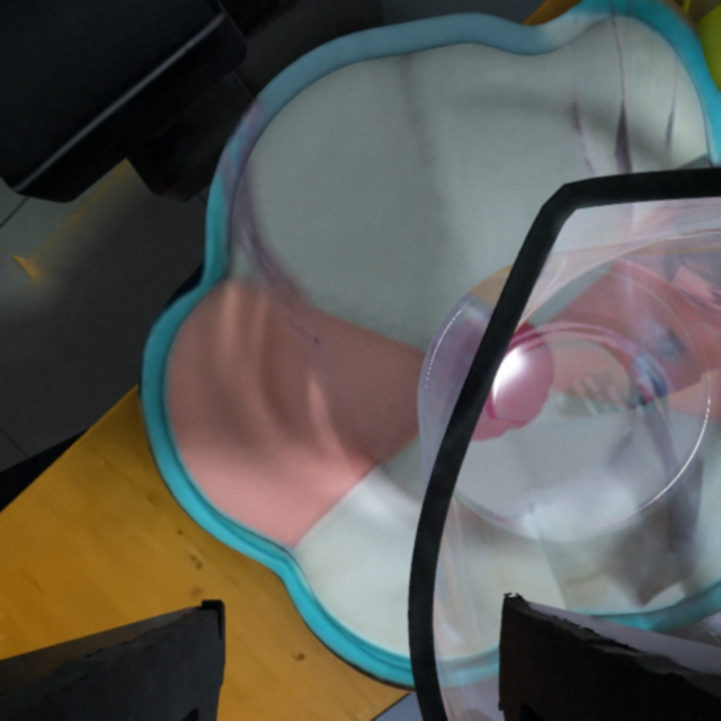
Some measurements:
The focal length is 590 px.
1. How far is pixel column 248, row 194 from me, looking through this camera (cm)? Return JSON.
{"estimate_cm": 17.8}
2. How far is pixel column 141, row 217 from me, looking through this camera (cm)? Return JSON.
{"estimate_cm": 107.2}
3. How far is pixel column 145, row 398 from me, looking through this camera (cm)? Return JSON.
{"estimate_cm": 18.7}
4. How far is pixel column 294, row 518 from me, looking through this camera (cm)? Return JSON.
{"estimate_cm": 19.2}
5. How far is pixel column 167, row 101 from me, looking through this camera (cm)? Return JSON.
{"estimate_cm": 34.9}
6. How far is pixel column 269, row 560 from me, looking through this camera (cm)? Return JSON.
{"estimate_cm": 19.2}
7. If you measured straight from pixel column 167, row 101 to pixel column 141, row 217 with a ruler, what would you get (cm)? Return JSON.
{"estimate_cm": 78.4}
